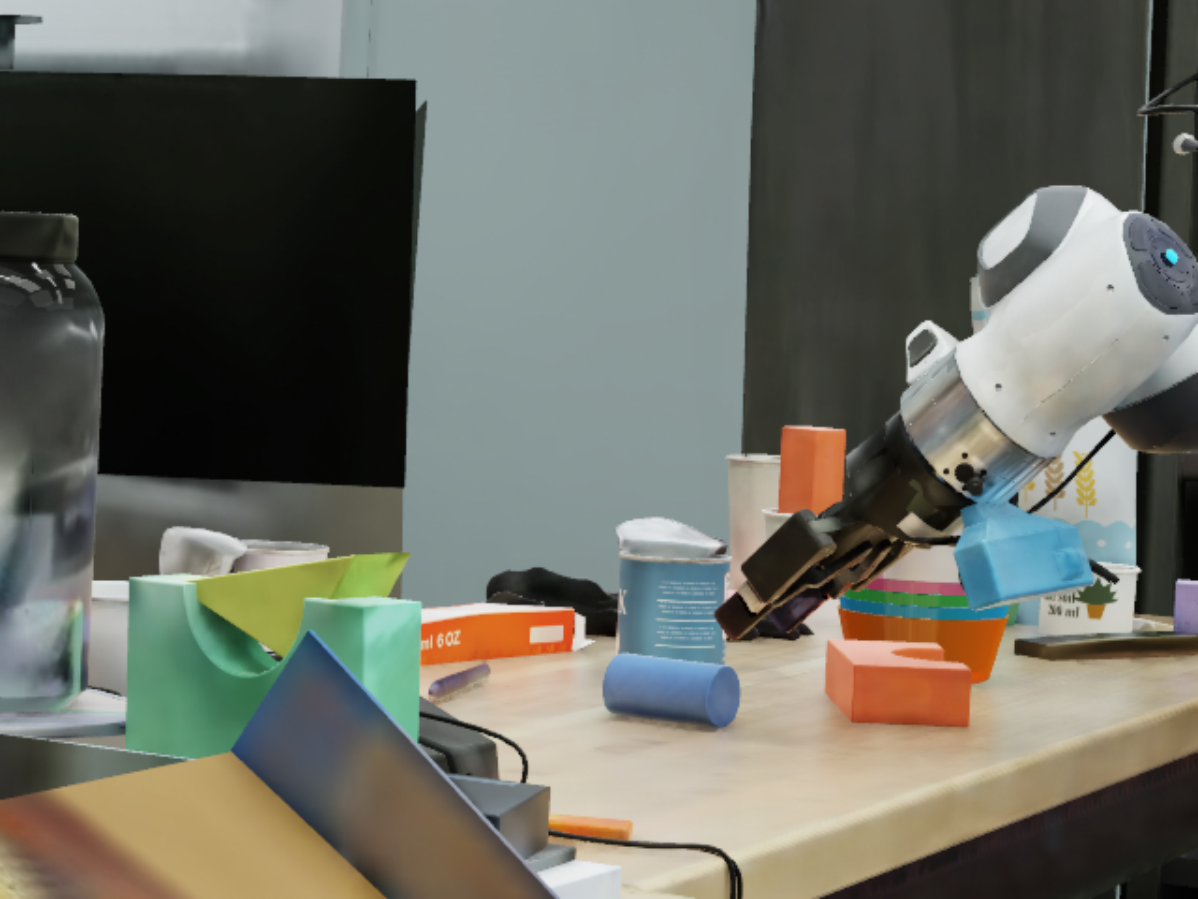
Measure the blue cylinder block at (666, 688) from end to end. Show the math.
Physical size ≈ 8.5 cm
Edge pixels: (603, 681), (739, 698)
Size in the image = √((739 − 603)² + (698 − 681)²) = 137 px
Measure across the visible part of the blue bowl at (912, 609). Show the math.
Physical size ≈ 11.5 cm
Edge pixels: (840, 605), (1006, 614)
Size in the image = √((1006 − 840)² + (614 − 605)²) = 166 px
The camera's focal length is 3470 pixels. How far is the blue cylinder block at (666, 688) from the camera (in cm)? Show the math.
Distance from the camera = focal length × physical size ÷ size in the image = 3470 × 8.5 ÷ 137 = 215.3 cm
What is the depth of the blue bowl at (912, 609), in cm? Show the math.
Distance from the camera = focal length × physical size ÷ size in the image = 3470 × 11.5 ÷ 166 = 240.4 cm
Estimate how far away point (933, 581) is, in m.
2.397
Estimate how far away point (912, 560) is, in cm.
239.8
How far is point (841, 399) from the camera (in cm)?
338.5
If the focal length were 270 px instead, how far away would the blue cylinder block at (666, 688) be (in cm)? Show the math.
Distance from the camera = focal length × physical size ÷ size in the image = 270 × 8.5 ÷ 137 = 16.8 cm
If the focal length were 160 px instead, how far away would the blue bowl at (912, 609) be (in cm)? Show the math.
Distance from the camera = focal length × physical size ÷ size in the image = 160 × 11.5 ÷ 166 = 11.1 cm
